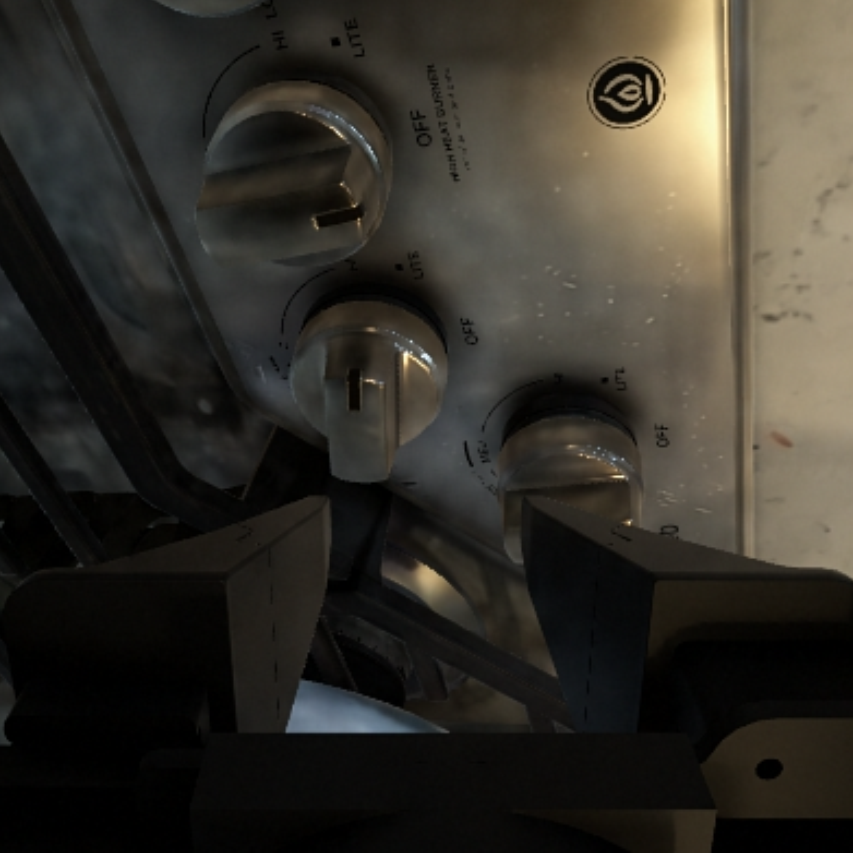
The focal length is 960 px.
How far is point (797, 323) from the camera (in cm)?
26.4
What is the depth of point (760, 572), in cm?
12.2
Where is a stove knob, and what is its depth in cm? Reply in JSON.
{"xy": [310, 182], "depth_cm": 20.1}
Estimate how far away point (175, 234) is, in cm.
25.7
